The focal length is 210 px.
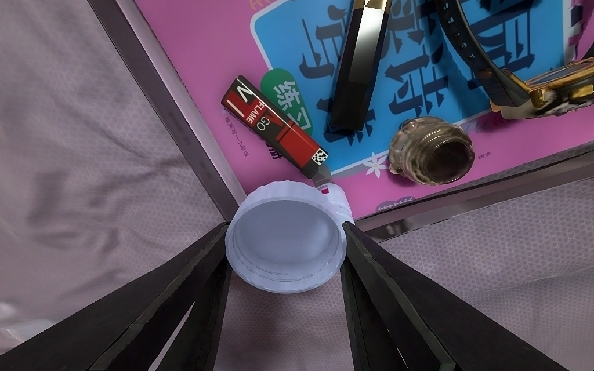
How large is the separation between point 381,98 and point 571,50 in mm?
115

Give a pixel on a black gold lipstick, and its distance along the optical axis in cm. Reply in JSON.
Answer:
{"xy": [352, 68], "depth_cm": 11.8}

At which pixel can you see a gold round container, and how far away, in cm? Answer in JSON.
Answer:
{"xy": [444, 162], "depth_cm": 14.2}

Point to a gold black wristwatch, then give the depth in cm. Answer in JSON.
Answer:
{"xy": [576, 82], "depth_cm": 10.2}

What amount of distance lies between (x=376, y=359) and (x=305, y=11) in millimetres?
173

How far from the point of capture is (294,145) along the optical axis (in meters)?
0.148

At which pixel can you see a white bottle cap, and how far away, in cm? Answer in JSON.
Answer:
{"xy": [301, 241], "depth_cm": 10.5}

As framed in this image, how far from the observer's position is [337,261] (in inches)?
3.56

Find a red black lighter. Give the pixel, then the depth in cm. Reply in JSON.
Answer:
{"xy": [269, 126], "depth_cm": 14.4}

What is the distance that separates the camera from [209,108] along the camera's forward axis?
5.94 inches

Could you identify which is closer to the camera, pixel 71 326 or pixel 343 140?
pixel 71 326

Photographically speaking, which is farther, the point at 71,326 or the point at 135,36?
the point at 135,36

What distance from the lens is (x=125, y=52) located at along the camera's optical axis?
11.4cm

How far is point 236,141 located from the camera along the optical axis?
158 mm

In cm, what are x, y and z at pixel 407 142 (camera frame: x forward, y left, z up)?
(13.4, -7.0, 2.8)

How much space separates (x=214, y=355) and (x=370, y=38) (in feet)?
0.531

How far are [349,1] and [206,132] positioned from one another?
0.125 m

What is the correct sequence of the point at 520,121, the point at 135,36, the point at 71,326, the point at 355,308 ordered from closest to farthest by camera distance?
the point at 71,326 → the point at 355,308 → the point at 135,36 → the point at 520,121

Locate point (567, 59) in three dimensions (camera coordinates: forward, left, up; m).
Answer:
(0.130, -0.168, 0.078)

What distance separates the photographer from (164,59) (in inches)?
5.55

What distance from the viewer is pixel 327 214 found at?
0.080 metres

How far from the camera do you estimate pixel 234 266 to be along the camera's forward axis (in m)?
0.090
